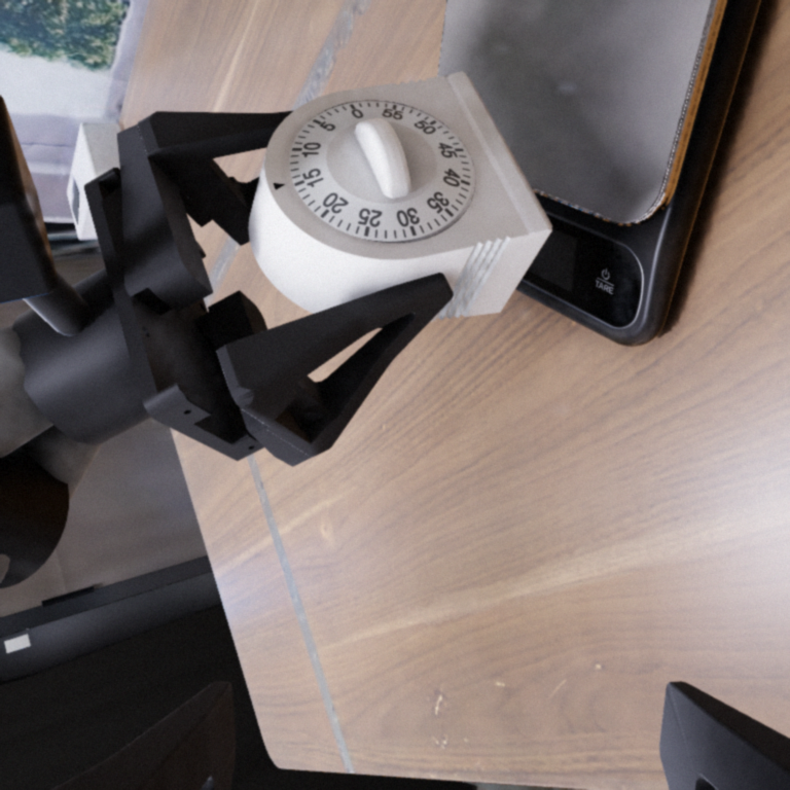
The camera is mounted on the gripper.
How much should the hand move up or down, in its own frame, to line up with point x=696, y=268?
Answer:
1.7 in up
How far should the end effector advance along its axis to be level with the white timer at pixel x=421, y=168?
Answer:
Around 6.5 in
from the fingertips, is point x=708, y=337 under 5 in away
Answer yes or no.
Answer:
No
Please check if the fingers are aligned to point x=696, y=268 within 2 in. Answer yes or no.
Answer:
No
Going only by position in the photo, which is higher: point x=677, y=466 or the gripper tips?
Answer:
Point x=677, y=466
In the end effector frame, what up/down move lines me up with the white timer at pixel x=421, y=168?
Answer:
3.3 in up
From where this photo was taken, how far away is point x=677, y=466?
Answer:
Around 13.4 in
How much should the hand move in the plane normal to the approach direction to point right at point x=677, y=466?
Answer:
4.5 in right, 1.6 in down
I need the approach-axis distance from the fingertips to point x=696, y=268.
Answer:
Around 8.2 in
